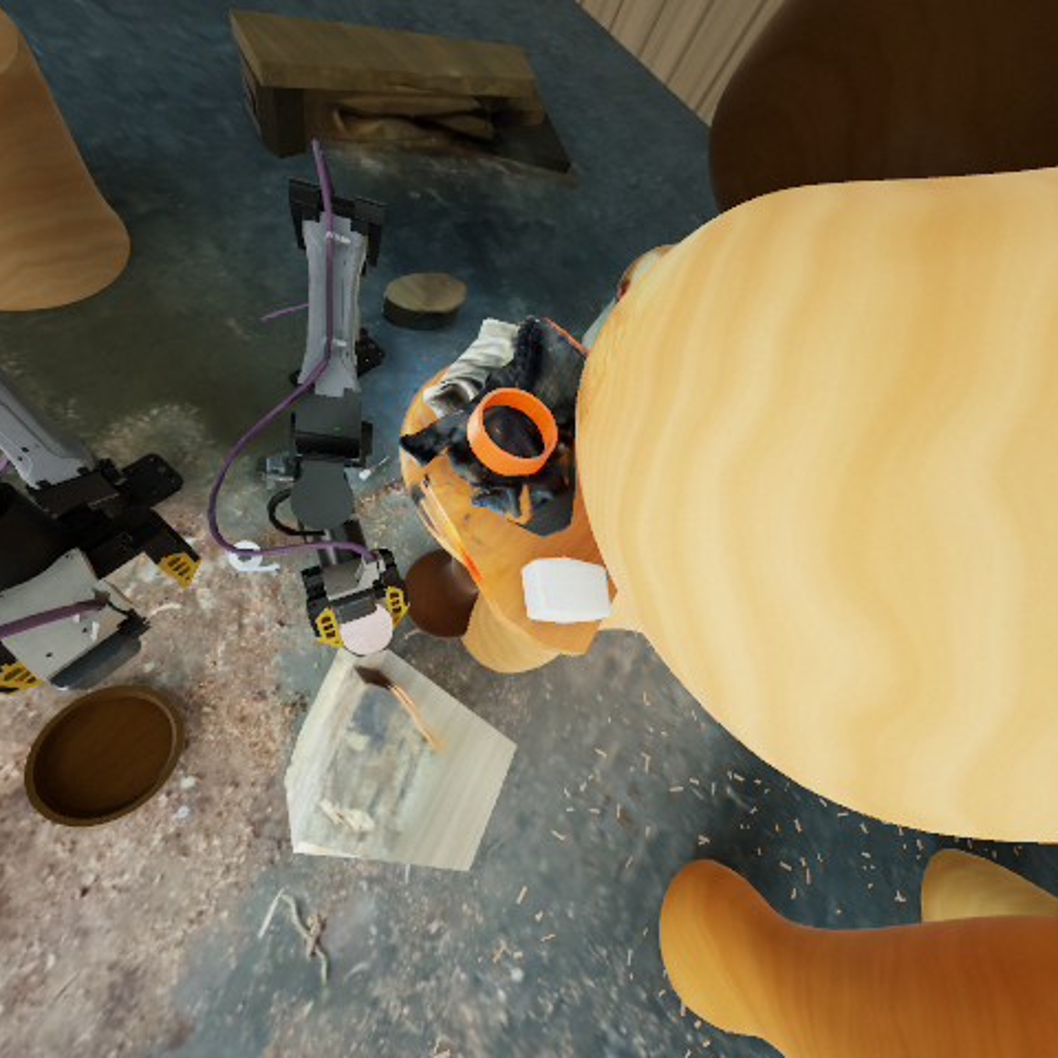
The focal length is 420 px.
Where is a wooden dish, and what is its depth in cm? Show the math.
Pixel: (89, 757)
Opposite edges: (59, 711), (147, 800)
Size in pixels = sqrt((147 - 59)^2 + (800 - 711)^2) = 125 px
Real size: about 16.0 cm
Depth = focal length * real size / size in pixels = 420 * 16.0 / 125 = 53.8 cm
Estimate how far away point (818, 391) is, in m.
0.18
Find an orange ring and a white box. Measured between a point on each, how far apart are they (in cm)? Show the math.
Orange ring: pixel (505, 463), depth: about 29.7 cm
White box: pixel (574, 598), depth: about 29.5 cm
Difference in the image plane: about 10.7 cm
Depth difference = 29.7 - 29.5 = 0.2 cm
Straight-line distance = sqrt(difference in the image plane^2 + depth difference^2) = sqrt(10.7^2 + 0.2^2) = 10.7 cm
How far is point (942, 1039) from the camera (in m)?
0.36
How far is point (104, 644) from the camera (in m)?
0.26
